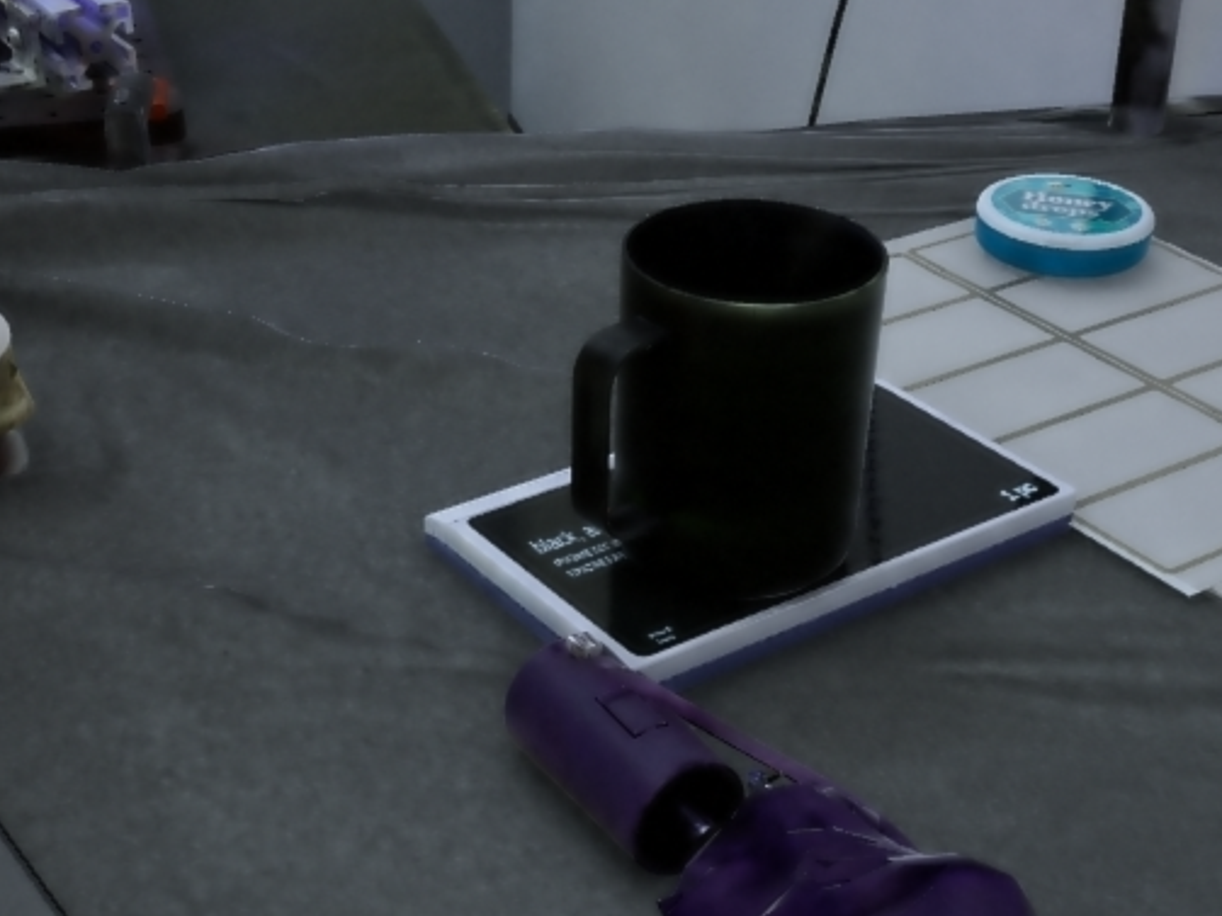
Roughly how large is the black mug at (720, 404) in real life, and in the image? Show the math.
Physical size ≈ 12.8 cm
Edge pixels: (696, 595), (746, 199)
Size in pixels = sqrt((746 - 696)^2 + (595 - 199)^2) = 399 px
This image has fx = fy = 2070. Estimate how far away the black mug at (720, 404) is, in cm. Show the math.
Depth = focal length * physical size / size in pixels = 2070 * 12.8 / 399 = 66.4 cm
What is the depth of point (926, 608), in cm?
69.3
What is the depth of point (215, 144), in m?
1.02
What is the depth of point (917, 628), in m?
0.68
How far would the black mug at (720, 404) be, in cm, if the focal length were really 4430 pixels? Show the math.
Depth = focal length * physical size / size in pixels = 4430 * 12.8 / 399 = 142.1 cm
